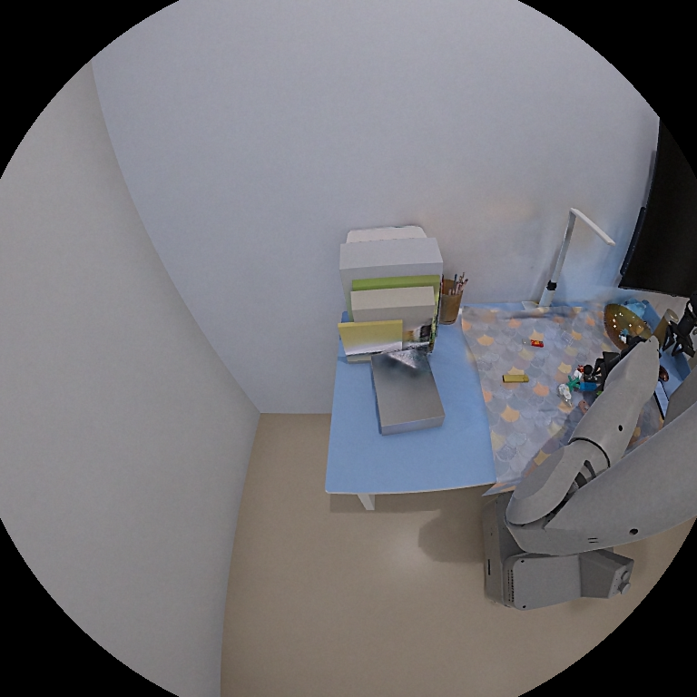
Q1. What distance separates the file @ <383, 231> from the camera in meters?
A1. approximately 0.65 metres

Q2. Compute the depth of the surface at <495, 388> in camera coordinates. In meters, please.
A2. approximately 0.64 metres

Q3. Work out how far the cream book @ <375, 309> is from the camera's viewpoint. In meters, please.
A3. approximately 0.60 metres

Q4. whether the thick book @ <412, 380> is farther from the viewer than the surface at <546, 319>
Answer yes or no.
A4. no

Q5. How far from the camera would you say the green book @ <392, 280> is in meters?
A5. approximately 0.58 metres

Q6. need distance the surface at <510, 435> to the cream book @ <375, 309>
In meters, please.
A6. approximately 0.45 metres

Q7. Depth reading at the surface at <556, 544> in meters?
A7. approximately 0.19 metres

